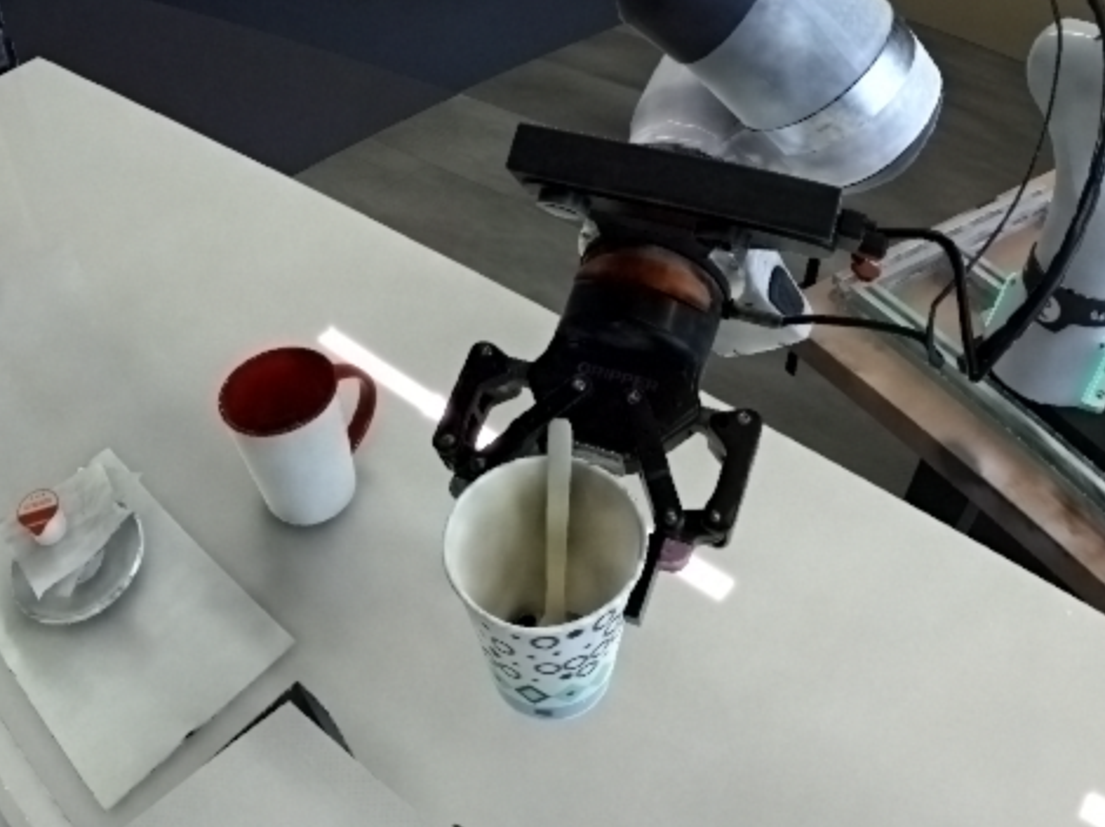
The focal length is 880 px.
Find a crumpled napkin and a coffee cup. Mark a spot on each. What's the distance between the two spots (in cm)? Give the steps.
Crumpled napkin: at (99, 522), depth ≈ 55.1 cm
Coffee cup: at (501, 525), depth ≈ 39.3 cm
Gap in the image plane ≈ 32.6 cm
Depth gap = 55.1 − 39.3 = 15.8 cm
Distance = √(gap in the image plane² + depth gap²) = √(32.6² + 15.8²) = 36.2 cm
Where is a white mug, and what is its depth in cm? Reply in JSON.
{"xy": [304, 482], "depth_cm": 59.5}
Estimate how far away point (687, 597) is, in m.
0.614
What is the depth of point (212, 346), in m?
0.771
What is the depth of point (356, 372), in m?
0.629
